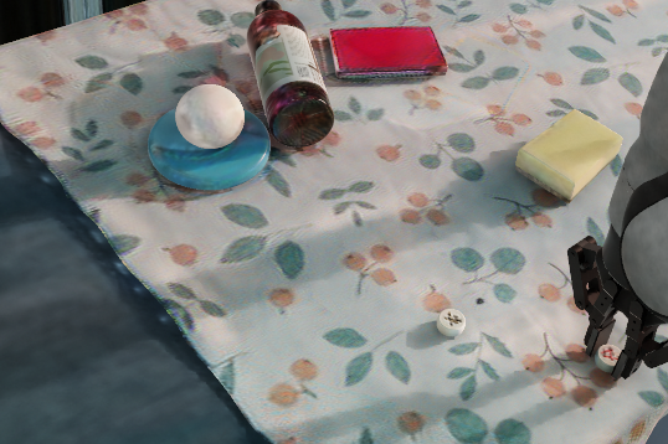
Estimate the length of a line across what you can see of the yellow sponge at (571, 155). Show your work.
Real size ~ 7.0 cm
Opposite edges: (545, 130), (594, 178)
Apparent size = sqrt((594 - 545)**2 + (178 - 130)**2) = 69 px
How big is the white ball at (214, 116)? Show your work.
Real size ~ 6.3 cm
Opposite edges: (175, 116), (244, 116)
Apparent size = 244 - 175 = 69 px
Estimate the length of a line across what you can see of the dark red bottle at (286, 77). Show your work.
Real size ~ 6.4 cm
Opposite edges: (258, 87), (318, 67)
Apparent size = sqrt((318 - 258)**2 + (87 - 67)**2) = 63 px
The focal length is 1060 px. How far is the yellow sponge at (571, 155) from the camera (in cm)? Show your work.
Depth = focal length * real size / apparent size = 1060 * 7.0 / 69 = 107.5 cm
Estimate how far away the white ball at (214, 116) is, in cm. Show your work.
Depth = focal length * real size / apparent size = 1060 * 6.3 / 69 = 96.8 cm
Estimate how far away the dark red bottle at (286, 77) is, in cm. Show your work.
Depth = focal length * real size / apparent size = 1060 * 6.4 / 63 = 107.7 cm
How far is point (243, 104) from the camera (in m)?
1.094
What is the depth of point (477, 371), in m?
0.892
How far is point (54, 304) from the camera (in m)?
0.878
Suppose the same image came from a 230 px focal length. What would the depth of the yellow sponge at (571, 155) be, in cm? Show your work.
Depth = focal length * real size / apparent size = 230 * 7.0 / 69 = 23.3 cm
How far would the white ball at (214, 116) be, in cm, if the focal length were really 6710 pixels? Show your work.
Depth = focal length * real size / apparent size = 6710 * 6.3 / 69 = 612.7 cm
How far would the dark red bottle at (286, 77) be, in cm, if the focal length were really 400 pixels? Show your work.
Depth = focal length * real size / apparent size = 400 * 6.4 / 63 = 40.6 cm
